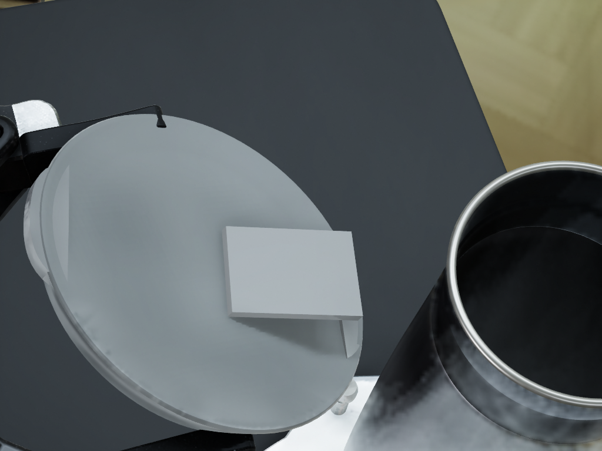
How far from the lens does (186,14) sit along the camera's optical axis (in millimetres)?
780

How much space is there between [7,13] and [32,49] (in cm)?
2.7

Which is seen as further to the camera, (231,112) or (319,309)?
(231,112)

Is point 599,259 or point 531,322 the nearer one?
point 599,259

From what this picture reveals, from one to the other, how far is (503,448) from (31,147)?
0.184m

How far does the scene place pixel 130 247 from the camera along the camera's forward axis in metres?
0.349

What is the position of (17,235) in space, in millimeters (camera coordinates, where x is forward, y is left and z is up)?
(706, 136, -5)

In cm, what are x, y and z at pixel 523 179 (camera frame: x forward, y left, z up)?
(45.7, -6.9, 1.4)

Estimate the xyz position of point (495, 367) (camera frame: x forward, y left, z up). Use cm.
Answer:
(42.2, -5.6, -4.1)

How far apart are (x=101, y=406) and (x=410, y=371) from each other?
0.222m

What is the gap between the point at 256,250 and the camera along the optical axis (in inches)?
14.39

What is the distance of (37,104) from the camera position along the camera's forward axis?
1.252 feet

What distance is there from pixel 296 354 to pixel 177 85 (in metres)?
0.416

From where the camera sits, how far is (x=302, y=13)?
0.789 meters

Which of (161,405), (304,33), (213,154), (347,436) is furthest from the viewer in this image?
(304,33)

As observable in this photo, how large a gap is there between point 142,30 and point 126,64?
23 mm

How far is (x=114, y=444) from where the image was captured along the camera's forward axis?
0.661 metres

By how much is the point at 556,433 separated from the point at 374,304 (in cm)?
27.0

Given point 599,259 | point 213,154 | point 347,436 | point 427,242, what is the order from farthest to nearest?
point 427,242 > point 347,436 > point 599,259 > point 213,154

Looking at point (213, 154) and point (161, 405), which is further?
point (213, 154)

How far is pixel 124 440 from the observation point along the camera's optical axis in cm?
66.2

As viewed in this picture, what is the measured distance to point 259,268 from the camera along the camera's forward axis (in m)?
0.362

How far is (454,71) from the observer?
0.782 m
